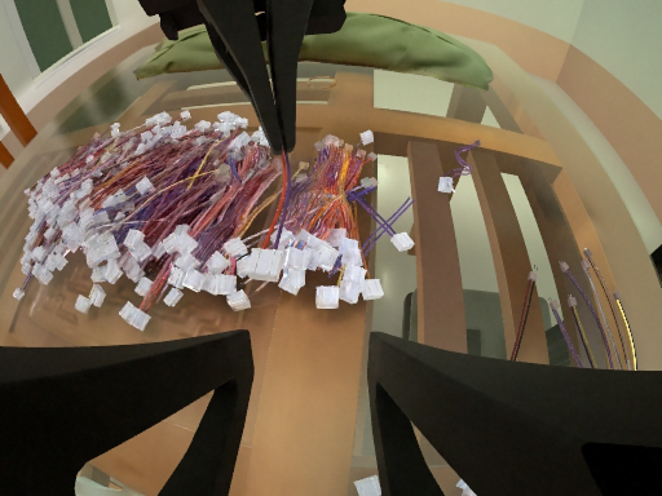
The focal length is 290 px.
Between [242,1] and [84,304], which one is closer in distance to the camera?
[242,1]

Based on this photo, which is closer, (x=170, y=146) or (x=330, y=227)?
(x=330, y=227)

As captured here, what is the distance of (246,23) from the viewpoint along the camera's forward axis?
77 mm

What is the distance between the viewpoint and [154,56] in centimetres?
33.9

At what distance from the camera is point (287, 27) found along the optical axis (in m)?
0.08

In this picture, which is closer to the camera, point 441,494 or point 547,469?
point 547,469

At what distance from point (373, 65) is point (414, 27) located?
0.09 meters

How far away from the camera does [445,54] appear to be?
282mm

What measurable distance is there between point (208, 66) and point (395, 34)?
245 millimetres

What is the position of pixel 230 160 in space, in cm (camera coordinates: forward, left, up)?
(18.2, 6.8, 5.9)

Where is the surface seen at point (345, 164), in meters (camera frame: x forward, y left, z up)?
(0.185, -0.010, 0.055)

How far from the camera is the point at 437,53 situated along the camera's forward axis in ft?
0.92

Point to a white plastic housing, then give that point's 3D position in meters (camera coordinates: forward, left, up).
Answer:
[270,271], at (0.083, 0.017, -0.007)

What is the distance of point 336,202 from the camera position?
0.16 m

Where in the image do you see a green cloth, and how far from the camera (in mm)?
(418, 43), 274 mm

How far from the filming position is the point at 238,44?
0.08 metres

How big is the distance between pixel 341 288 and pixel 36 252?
0.739ft

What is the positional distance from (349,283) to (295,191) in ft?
0.26

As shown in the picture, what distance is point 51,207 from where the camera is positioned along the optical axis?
0.14 metres
